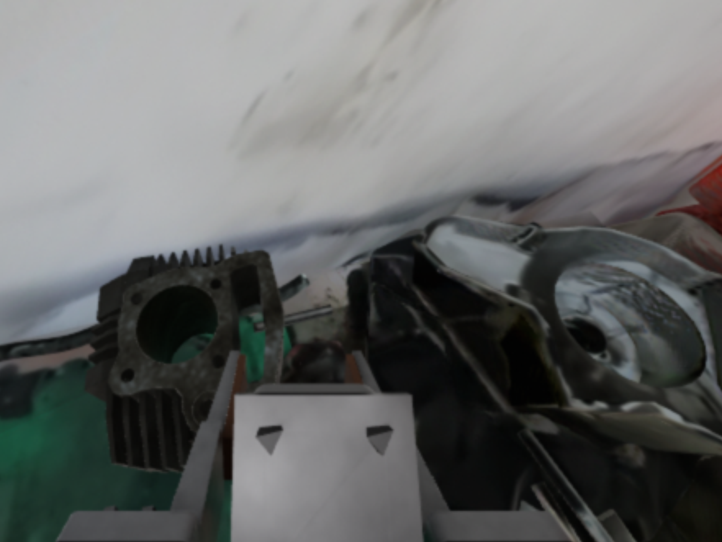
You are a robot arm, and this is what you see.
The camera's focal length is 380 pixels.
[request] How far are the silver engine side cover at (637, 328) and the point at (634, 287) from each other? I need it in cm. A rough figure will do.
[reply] approximately 3 centimeters
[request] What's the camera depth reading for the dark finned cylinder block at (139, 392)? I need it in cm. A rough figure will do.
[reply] approximately 22 centimeters
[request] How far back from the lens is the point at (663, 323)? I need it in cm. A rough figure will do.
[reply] approximately 33 centimeters
